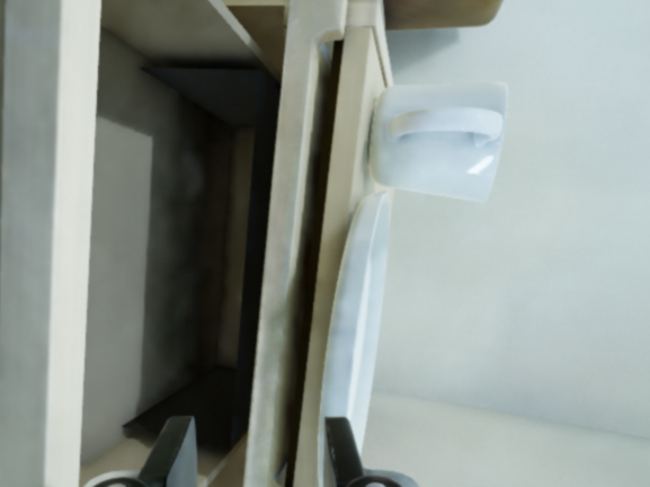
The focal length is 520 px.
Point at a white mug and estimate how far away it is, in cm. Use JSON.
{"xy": [425, 132], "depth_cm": 39.1}
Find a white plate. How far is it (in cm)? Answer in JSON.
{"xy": [362, 280], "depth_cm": 32.4}
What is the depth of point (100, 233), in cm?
38.1
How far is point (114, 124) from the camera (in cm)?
38.2
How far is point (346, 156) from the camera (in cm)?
36.9
